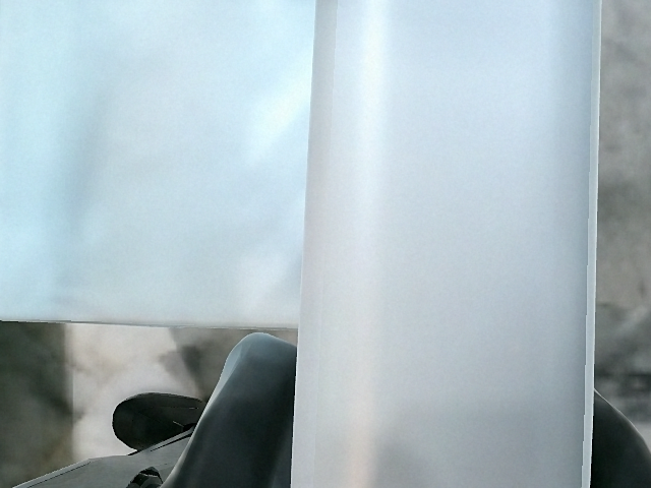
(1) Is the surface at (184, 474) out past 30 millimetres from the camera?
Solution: Yep.
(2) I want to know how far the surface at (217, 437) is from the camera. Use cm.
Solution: 6.7 centimetres.
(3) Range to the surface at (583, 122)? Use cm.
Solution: 5.3 centimetres.
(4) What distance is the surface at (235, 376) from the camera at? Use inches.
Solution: 3.1 inches.
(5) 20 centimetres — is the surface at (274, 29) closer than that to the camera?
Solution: Nope.
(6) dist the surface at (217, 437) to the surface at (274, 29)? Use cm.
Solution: 41.3 centimetres.
